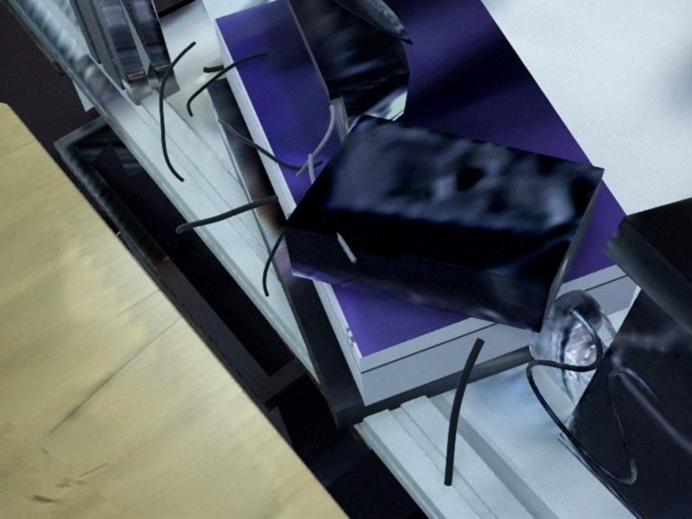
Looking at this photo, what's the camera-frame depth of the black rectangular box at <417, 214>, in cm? Approximately 48.1 cm
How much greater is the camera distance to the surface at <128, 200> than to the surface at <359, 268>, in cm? Approximately 60.5 cm
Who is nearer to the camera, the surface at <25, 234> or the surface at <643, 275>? The surface at <643, 275>
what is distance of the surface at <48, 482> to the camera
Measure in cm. Approximately 49.0 cm
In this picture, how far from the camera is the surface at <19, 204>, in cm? Approximately 59.6 cm
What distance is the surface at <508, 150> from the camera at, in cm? Approximately 50.0 cm
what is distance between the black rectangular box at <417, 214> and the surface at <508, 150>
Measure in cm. Approximately 6.4 cm
